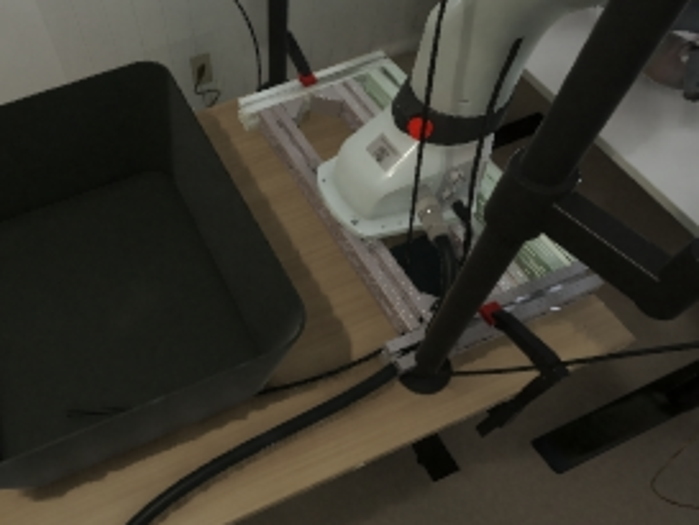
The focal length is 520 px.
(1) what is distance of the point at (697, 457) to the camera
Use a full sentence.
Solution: Looking through the camera, the point at (697, 457) is about 144.0 cm away.
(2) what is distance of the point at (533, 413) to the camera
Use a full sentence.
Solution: Looking through the camera, the point at (533, 413) is about 144.3 cm away.
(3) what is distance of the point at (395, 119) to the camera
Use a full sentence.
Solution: Looking through the camera, the point at (395, 119) is about 66.7 cm away.
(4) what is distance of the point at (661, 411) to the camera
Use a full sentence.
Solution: Looking through the camera, the point at (661, 411) is about 146.4 cm away.
